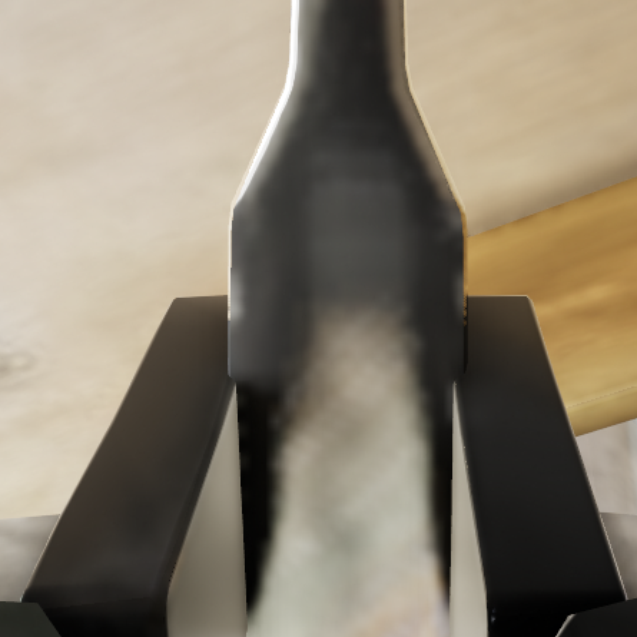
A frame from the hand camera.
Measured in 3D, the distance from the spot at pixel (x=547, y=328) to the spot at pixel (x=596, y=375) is 15 millimeters.
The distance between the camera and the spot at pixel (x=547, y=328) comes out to 153 millimeters.
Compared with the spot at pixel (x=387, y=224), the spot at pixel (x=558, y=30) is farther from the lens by 96 millimeters.
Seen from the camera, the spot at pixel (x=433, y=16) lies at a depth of 158 millimeters.
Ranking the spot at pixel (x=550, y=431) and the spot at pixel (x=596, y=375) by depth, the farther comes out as the spot at pixel (x=596, y=375).
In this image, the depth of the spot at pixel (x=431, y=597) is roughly 73 millimeters.
